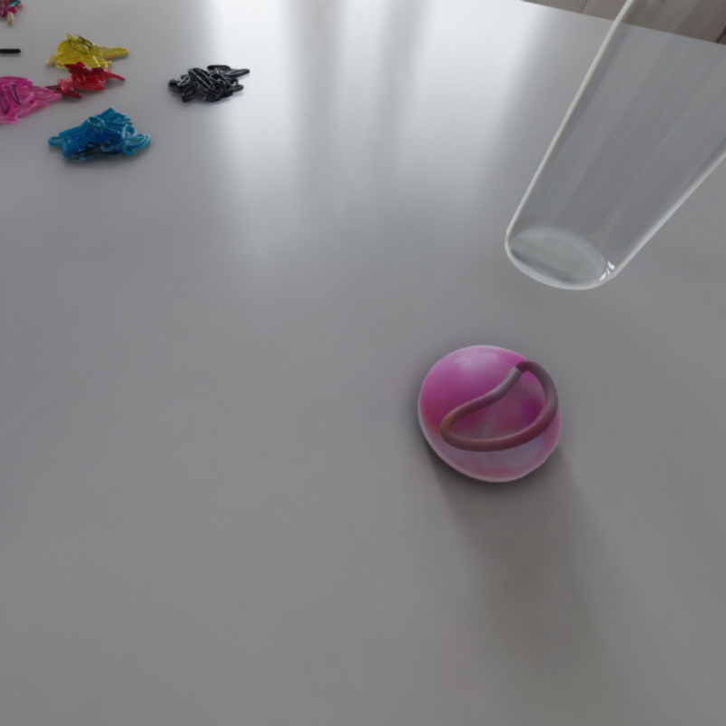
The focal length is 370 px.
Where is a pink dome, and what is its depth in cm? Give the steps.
Pixel: (491, 407)
Edge pixels: (471, 477), (508, 349)
Apparent size = √((508 − 471)² + (477 − 349)²) = 133 px
Real size ≈ 4.5 cm
Depth = focal length × real size / apparent size = 370 × 4.5 / 133 = 12.5 cm
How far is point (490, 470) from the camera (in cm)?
11.7
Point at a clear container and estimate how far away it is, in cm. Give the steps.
Pixel: (639, 98)
Edge pixels: (597, 53), (718, 164)
Apparent size = √((718 − 597)² + (164 − 53)²) = 164 px
Real size ≈ 5.5 cm
Depth = focal length × real size / apparent size = 370 × 5.5 / 164 = 12.4 cm
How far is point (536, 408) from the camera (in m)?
0.11
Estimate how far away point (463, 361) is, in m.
0.13
